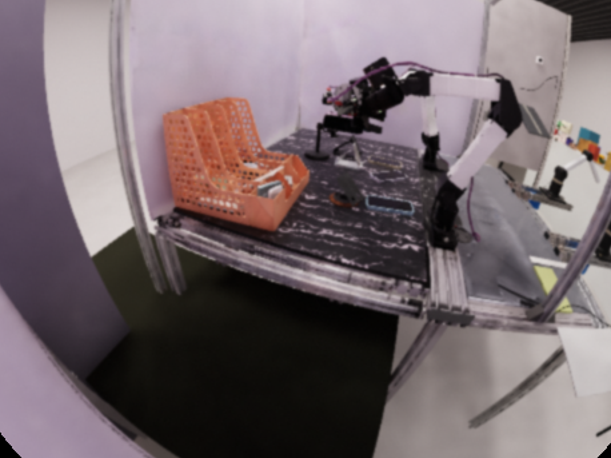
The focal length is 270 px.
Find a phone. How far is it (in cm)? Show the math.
Location: (380, 202)
Opposite edges: (365, 201), (413, 209)
Span in pixels = √((413 − 365)² + (209 − 201)²) = 49 px
True span ≈ 15.4 cm
Depth = focal length × true span ÷ span in pixels = 270 × 15.4 ÷ 49 = 84.9 cm
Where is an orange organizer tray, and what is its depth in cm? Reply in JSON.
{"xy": [192, 136], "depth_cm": 60.8}
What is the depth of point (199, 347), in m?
0.630
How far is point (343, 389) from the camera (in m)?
0.562
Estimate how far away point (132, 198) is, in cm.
61.5
